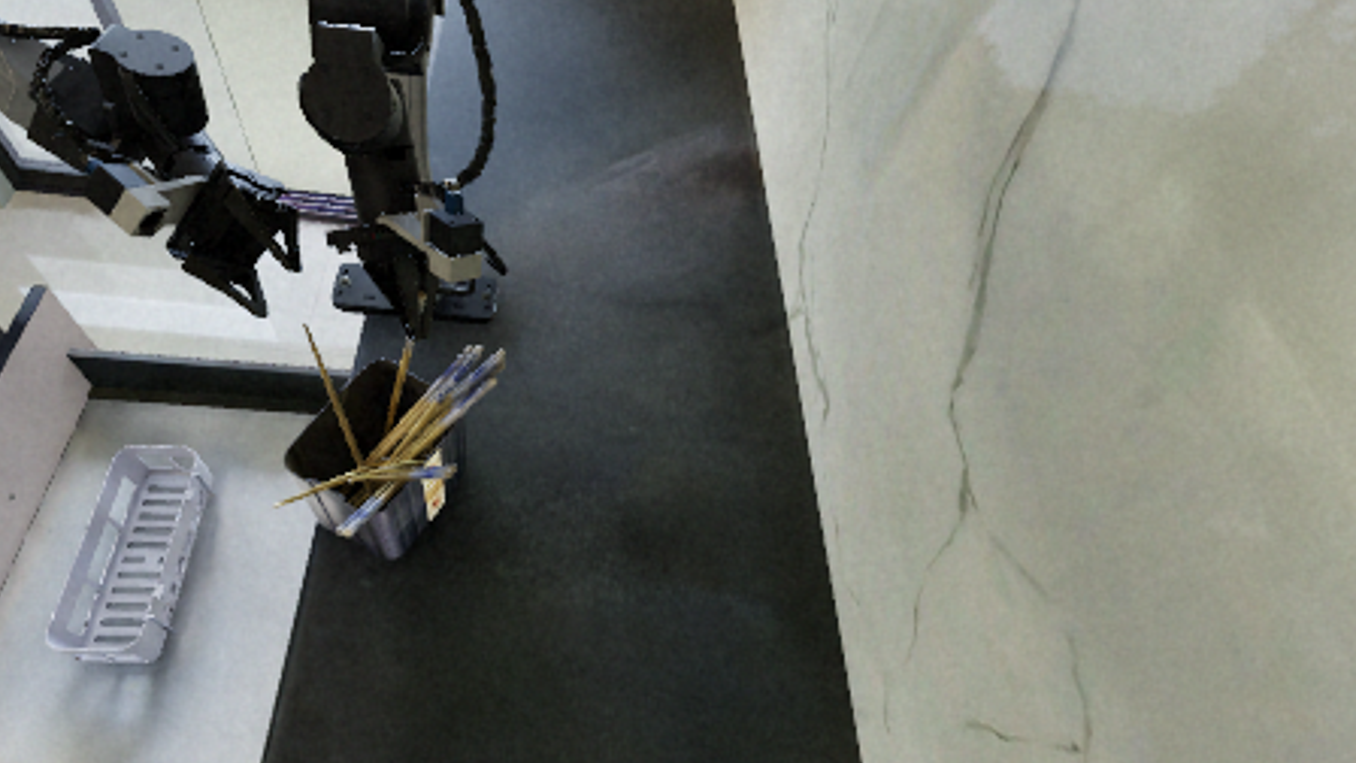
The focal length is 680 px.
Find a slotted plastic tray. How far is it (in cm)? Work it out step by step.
Location: (149, 637)
Endpoints: (98, 662), (180, 448)
Apparent size = √((180 - 98)² + (662 - 448)²) = 229 px
True size ≈ 27.0 cm
Distance from the camera = focal length · true size / apparent size = 680 · 27.0 / 229 = 80.2 cm
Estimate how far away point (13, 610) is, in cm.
81.6
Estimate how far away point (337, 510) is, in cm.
64.4
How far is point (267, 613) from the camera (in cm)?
85.1
